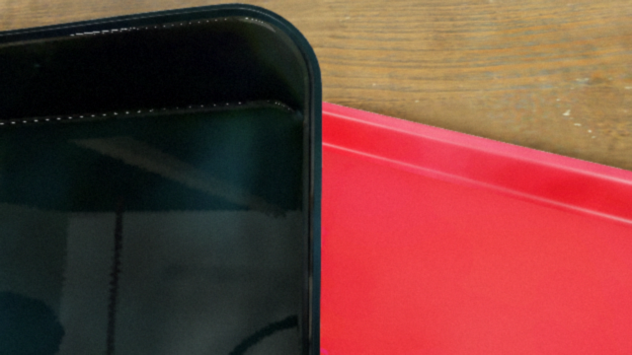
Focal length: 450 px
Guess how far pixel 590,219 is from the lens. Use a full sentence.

The depth at pixel 590,219 is 0.19 m.

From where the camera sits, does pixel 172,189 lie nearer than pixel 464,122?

Yep.

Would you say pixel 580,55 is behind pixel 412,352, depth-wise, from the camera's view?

Yep.

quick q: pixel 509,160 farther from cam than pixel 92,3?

Nope.

